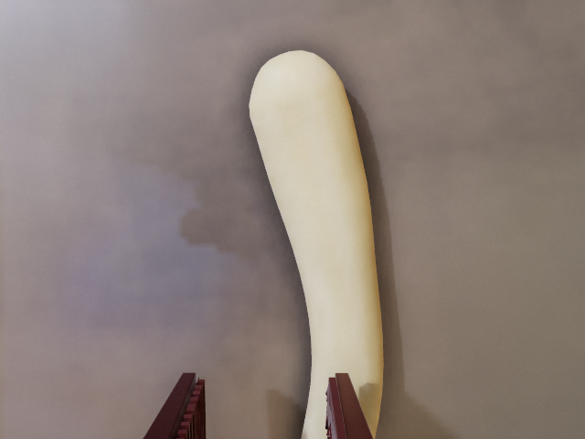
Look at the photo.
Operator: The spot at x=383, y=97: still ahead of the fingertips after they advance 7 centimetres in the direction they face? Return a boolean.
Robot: False
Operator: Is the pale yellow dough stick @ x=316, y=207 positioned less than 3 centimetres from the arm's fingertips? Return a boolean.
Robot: False
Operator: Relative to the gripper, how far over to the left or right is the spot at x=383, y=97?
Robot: Right by 3.9 centimetres.
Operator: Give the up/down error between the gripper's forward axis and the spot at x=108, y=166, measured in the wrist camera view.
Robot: Up by 6.9 centimetres.
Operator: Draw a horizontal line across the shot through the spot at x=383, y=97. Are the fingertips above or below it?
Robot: Below.
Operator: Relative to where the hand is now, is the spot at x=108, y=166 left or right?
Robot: Left.
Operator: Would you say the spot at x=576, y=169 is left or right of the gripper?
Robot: Right.
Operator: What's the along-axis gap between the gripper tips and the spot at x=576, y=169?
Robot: 5.4 centimetres.
